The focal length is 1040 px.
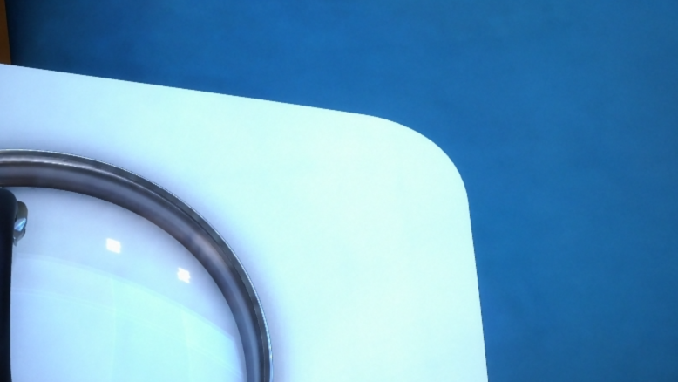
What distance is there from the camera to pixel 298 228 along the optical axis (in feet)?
1.26

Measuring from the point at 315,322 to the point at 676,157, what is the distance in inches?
15.59

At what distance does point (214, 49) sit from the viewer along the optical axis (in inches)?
26.44

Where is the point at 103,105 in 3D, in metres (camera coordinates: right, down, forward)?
(-0.092, -0.033, 0.404)

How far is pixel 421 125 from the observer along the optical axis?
658 millimetres

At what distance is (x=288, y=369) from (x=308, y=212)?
0.07 metres

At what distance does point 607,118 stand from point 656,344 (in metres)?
0.16

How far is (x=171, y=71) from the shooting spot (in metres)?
0.65

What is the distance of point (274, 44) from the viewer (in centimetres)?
68.2

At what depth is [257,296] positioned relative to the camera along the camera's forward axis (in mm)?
347

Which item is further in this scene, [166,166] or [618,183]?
[618,183]

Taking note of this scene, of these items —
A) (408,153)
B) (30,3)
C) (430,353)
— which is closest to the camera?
(430,353)

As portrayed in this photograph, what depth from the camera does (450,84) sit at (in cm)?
68.3

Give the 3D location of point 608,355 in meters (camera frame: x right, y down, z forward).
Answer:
(0.153, 0.093, 0.593)

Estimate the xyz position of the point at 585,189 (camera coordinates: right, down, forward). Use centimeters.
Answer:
(15.3, -0.1, 64.8)

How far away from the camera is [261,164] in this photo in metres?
0.40

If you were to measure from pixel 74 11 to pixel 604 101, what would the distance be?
1.170 ft

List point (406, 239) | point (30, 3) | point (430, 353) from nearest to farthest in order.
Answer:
point (430, 353)
point (406, 239)
point (30, 3)

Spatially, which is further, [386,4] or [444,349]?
[386,4]

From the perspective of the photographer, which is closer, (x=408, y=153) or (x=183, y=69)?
(x=408, y=153)

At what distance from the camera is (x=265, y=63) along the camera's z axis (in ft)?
2.20

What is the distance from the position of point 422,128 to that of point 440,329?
30.1 centimetres

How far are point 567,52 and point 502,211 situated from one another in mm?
153
